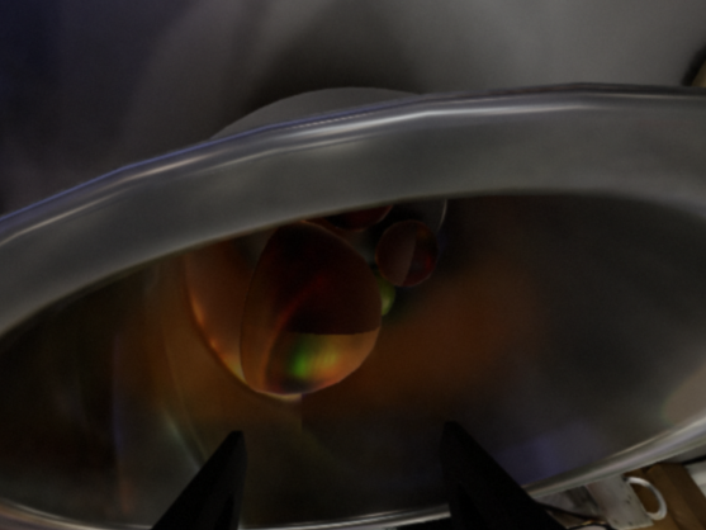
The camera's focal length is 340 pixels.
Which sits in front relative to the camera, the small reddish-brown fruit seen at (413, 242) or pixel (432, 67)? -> pixel (432, 67)
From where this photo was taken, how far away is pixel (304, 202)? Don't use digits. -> twenty-four millimetres
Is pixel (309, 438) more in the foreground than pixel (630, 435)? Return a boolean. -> false
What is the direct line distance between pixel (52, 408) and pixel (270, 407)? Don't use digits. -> ninety-three millimetres
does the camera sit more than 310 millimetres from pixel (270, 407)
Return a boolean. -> false
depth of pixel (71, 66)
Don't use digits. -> one hundred millimetres
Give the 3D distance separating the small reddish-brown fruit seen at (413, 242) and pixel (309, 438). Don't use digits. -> one hundred one millimetres
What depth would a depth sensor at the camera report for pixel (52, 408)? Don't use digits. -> seventy-two millimetres
